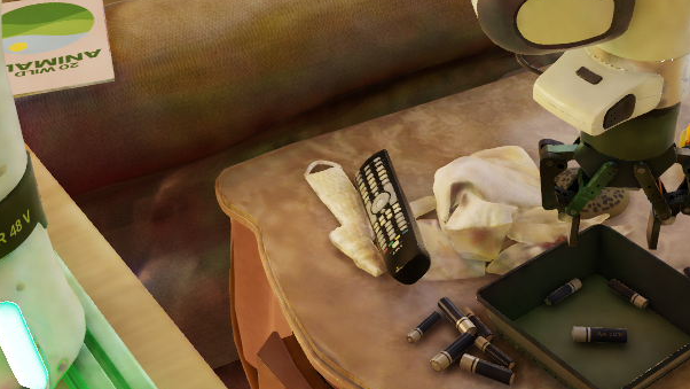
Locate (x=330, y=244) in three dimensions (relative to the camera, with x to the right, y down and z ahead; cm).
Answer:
(-1.5, 5.3, 128.4)

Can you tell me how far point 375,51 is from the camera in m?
1.46

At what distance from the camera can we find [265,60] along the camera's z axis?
139.1cm

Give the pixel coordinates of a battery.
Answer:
(605, 336)

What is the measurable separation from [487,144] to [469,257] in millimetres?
216

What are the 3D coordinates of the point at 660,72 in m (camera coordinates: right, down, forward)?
(0.235, -0.091, 0.906)

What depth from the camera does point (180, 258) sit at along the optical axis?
1688 millimetres

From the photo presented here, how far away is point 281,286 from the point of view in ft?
4.05

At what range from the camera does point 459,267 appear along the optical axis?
124.5cm

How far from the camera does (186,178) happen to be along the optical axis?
5.139 feet

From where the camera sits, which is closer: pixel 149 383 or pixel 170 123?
pixel 149 383

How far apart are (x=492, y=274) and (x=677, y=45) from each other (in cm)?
40.5

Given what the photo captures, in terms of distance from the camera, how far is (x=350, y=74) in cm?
146.5

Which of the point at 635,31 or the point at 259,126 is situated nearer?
the point at 635,31

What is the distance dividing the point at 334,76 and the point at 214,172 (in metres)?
0.24

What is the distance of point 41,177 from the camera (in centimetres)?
103.7

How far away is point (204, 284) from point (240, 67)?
1.528ft

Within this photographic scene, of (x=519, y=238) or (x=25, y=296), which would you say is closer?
(x=25, y=296)

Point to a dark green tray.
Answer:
(658, 326)

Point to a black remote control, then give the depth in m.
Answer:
(407, 243), 1.193 m
